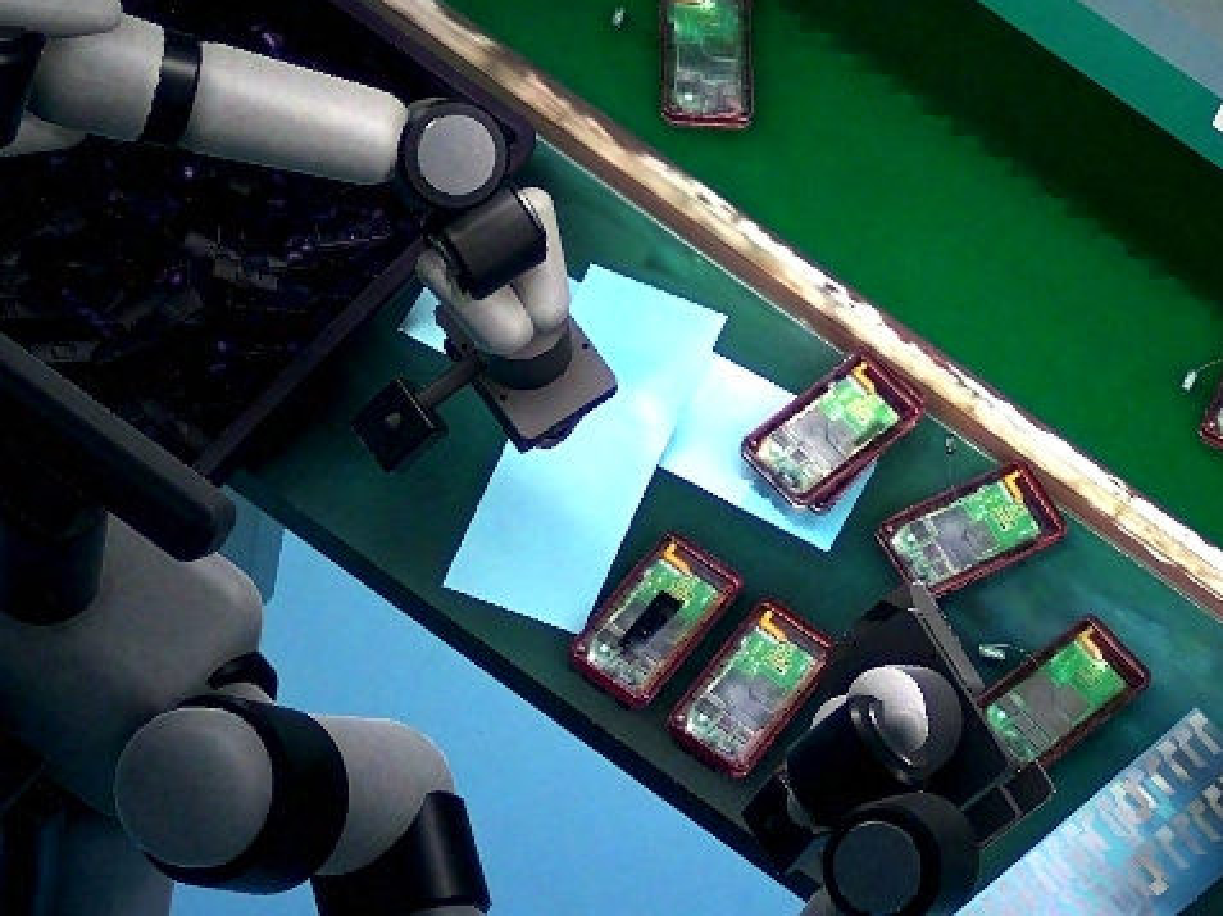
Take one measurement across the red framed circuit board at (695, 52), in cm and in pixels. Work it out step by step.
Physical span ≈ 5.9 cm
Edges: (661, 52), (753, 52)
Span in pixels = 753 - 661 = 92 px
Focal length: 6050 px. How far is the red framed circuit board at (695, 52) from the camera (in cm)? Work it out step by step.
Depth = focal length · physical span / span in pixels = 6050 · 5.9 / 92 = 388.0 cm
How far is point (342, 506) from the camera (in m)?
3.641
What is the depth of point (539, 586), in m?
3.635
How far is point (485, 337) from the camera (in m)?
3.435
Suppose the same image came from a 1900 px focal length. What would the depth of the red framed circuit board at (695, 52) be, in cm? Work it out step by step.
Depth = focal length · physical span / span in pixels = 1900 · 5.9 / 92 = 121.8 cm
